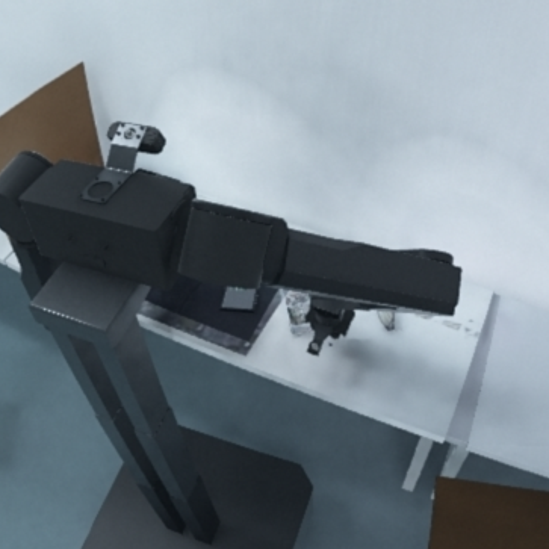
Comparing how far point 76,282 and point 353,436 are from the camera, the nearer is point 76,282.
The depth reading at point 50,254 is 86.6cm.
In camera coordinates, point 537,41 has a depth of 97.9cm.
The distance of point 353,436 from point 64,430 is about 113.3cm.
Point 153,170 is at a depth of 183.7cm.
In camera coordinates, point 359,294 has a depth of 83.0cm.
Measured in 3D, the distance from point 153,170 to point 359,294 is 120.6cm.
